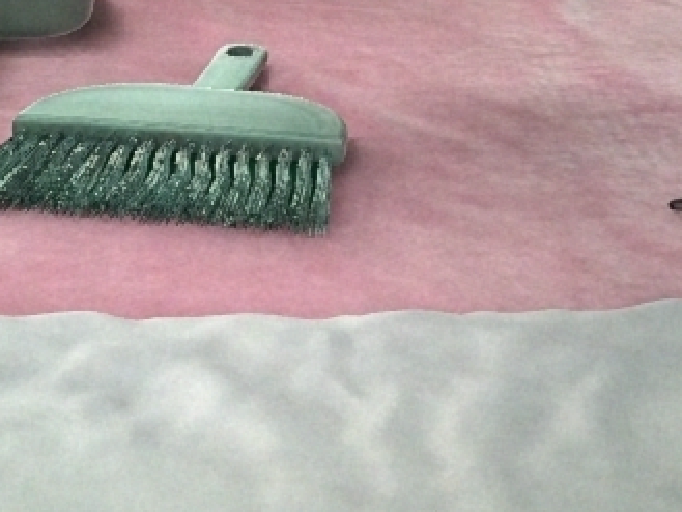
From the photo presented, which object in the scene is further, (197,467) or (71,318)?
(71,318)

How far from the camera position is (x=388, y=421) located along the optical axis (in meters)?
0.289

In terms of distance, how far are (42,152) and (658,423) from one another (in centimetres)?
23.8

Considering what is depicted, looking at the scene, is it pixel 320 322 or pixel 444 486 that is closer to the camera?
pixel 444 486

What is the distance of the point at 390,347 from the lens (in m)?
0.318

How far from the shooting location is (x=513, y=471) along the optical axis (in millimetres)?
273

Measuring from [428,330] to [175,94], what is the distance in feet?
0.665

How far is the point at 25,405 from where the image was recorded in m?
0.287

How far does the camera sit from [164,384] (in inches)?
11.82

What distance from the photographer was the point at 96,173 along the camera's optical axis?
427mm

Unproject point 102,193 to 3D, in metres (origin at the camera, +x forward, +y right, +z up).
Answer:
(0.410, -0.076, 0.020)

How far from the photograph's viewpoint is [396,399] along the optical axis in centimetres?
29.8

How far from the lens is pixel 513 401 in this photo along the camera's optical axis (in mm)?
299

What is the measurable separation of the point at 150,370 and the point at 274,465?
48 millimetres

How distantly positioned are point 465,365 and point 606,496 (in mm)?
58

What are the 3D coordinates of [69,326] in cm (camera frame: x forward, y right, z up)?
(31.8, -6.7, -1.7)

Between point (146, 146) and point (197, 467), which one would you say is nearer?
point (197, 467)
